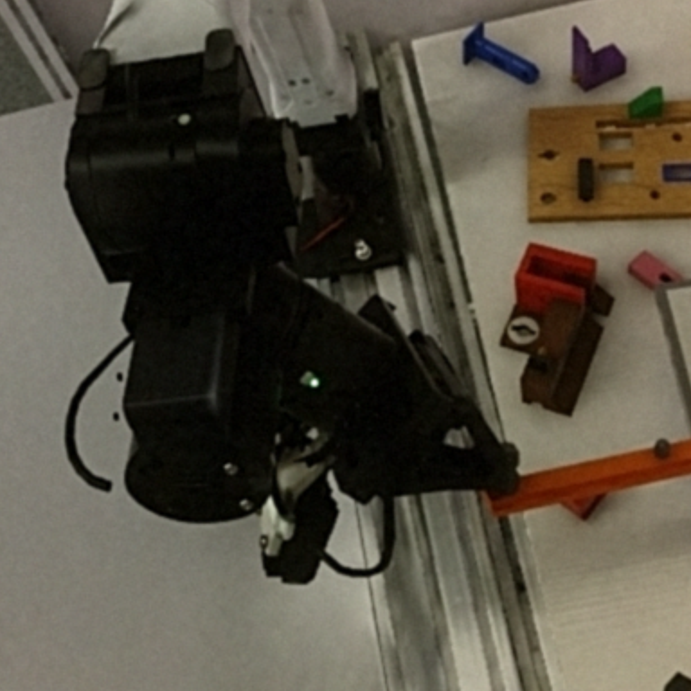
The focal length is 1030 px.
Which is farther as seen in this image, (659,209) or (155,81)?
(659,209)

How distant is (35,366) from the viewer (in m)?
0.90

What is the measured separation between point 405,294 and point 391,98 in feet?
0.81

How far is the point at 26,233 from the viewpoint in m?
0.98

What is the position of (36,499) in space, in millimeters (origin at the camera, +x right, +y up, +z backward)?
(-249, -124, -838)

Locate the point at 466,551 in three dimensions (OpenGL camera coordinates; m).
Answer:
(0.090, -0.152, -0.760)

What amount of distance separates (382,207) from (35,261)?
0.33 metres

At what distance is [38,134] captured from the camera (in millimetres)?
1040

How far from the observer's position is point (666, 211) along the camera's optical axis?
86.3cm

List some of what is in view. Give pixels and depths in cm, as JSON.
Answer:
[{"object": "long orange bar", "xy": [648, 459], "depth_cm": 56.2}, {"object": "dark brown block", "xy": [556, 342], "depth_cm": 78.9}, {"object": "blue peg", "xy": [479, 44], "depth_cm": 97.3}, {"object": "purple angular block", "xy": [587, 71], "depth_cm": 93.1}]

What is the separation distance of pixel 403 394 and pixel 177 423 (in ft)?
0.40

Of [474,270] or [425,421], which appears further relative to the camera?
[474,270]

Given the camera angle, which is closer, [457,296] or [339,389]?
[339,389]

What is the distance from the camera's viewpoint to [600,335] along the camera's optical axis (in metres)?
0.83

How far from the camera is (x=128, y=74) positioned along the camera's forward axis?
39.5 cm

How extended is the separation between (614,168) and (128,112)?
61.1 centimetres

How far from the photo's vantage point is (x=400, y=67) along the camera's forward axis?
3.400 ft

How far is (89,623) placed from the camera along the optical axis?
2.553ft
